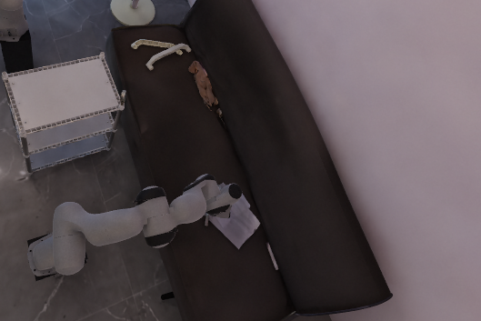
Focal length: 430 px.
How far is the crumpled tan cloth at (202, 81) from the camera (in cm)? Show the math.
Physical size ≈ 28.4 cm
Edge pixels: (193, 62), (212, 103)
Apparent size = sqrt((212 - 193)^2 + (103 - 62)^2) = 45 px
Depth = focal length * physical size / apparent size = 430 * 28.4 / 45 = 271.4 cm
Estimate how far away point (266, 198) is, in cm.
227.8
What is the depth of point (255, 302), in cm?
212.0
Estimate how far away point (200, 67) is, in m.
2.593
